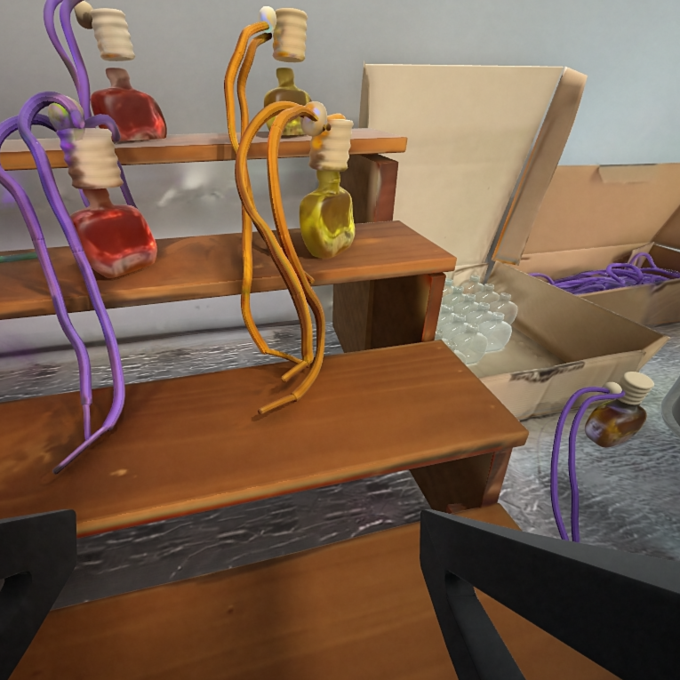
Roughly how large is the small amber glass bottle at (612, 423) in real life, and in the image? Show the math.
Actual size ≈ 4.0 cm
Edges: (594, 442), (632, 404)
Apparent size = sqrt((632 - 594)^2 + (442 - 404)^2) = 54 px
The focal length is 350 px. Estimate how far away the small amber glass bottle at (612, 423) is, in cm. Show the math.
Depth = focal length * actual size / apparent size = 350 * 4.0 / 54 = 25.9 cm
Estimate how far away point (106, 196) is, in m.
0.17
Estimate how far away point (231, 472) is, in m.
0.14
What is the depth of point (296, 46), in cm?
20.2
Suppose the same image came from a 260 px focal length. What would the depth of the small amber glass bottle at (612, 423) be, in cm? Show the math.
Depth = focal length * actual size / apparent size = 260 * 4.0 / 54 = 19.3 cm
